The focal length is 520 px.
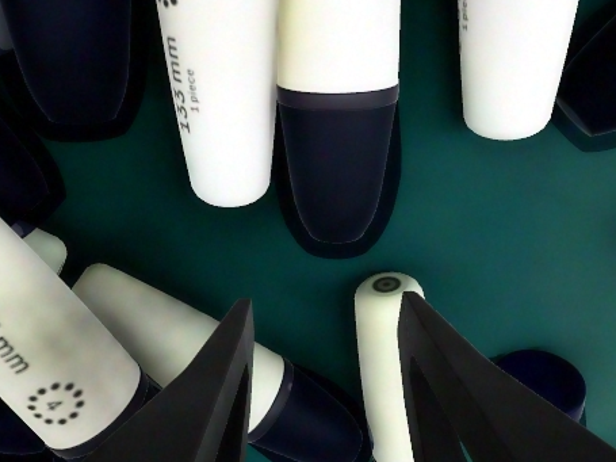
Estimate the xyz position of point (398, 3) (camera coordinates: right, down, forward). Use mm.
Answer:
(25, -63, 142)

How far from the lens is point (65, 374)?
0.151m

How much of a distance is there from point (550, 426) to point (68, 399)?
0.444 ft

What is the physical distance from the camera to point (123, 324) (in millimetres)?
185

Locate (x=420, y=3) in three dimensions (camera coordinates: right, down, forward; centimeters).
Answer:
(3.6, -7.3, 16.5)

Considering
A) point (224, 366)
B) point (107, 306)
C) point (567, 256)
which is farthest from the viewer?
point (567, 256)

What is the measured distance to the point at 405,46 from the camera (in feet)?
0.562

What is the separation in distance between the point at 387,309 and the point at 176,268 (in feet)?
0.279

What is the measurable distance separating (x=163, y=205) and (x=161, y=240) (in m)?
0.015

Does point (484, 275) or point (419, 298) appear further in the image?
point (484, 275)

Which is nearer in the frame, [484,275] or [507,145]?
[507,145]

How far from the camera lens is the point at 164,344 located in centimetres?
18.9

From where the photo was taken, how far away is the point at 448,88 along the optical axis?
17.9 centimetres

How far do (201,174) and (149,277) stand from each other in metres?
0.067

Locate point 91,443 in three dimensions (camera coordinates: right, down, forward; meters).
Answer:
(-0.068, 0.066, 0.160)

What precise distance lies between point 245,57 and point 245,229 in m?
0.077

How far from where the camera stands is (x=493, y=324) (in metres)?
0.230

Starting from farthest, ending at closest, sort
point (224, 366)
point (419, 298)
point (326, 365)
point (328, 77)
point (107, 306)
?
point (326, 365) → point (107, 306) → point (328, 77) → point (419, 298) → point (224, 366)

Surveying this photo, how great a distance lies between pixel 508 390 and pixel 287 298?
0.475 feet

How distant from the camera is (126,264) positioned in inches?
8.07

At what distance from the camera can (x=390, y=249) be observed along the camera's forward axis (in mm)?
209

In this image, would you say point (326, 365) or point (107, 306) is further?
point (326, 365)

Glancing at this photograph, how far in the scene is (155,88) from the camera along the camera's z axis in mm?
173
